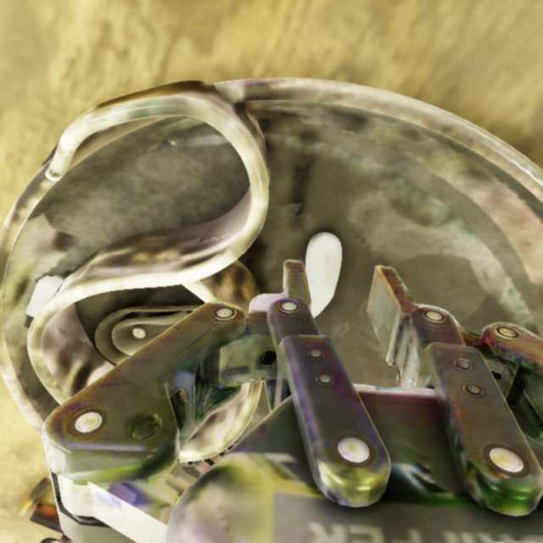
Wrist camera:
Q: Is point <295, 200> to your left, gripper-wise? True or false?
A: true
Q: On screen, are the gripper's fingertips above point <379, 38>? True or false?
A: false
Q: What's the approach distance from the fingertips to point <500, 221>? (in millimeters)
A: 6 mm
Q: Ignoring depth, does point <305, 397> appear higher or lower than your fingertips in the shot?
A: lower
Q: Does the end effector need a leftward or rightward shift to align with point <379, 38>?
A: right
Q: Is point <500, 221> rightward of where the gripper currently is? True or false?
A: true
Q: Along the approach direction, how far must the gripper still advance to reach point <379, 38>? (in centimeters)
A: 2.6 cm
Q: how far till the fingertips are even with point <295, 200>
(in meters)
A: 0.023 m
